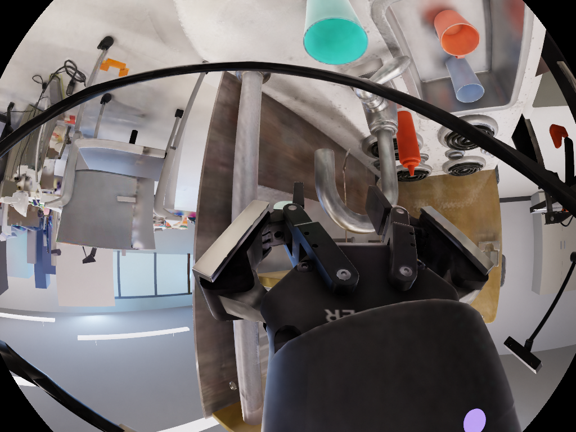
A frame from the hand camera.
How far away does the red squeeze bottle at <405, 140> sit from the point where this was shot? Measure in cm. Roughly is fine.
Around 28 centimetres.
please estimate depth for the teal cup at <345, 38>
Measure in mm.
Around 139 millimetres.
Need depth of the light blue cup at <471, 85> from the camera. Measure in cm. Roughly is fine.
Around 21 centimetres.
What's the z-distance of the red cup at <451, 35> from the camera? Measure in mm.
Around 164 millimetres.
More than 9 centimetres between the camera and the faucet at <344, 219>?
Yes.
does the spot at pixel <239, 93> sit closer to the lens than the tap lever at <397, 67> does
No.
